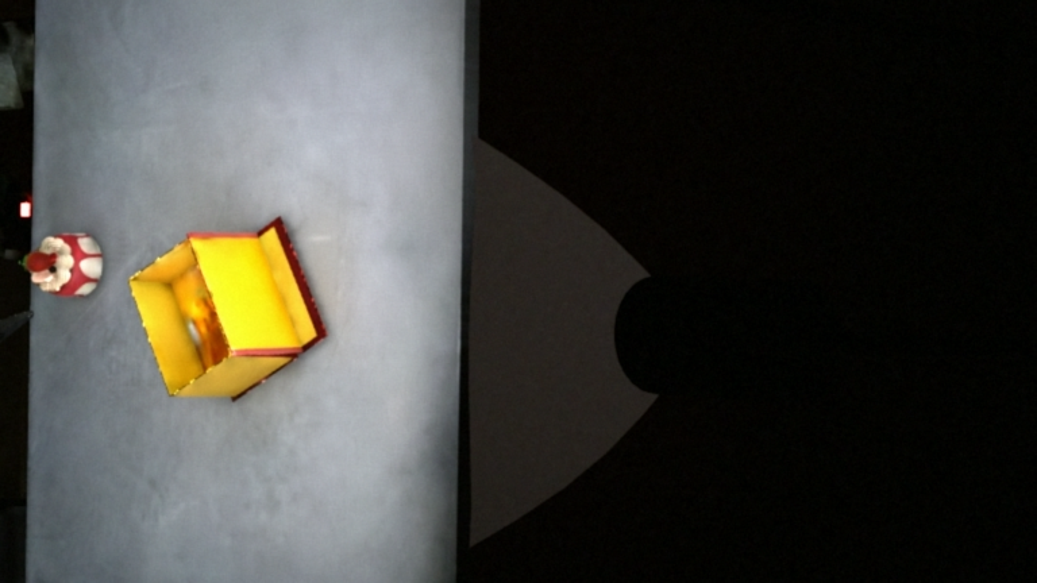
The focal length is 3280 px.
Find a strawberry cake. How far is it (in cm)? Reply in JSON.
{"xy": [77, 269], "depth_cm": 346.6}
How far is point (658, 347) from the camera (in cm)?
249.2
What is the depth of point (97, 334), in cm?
349.1
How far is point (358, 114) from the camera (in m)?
3.279
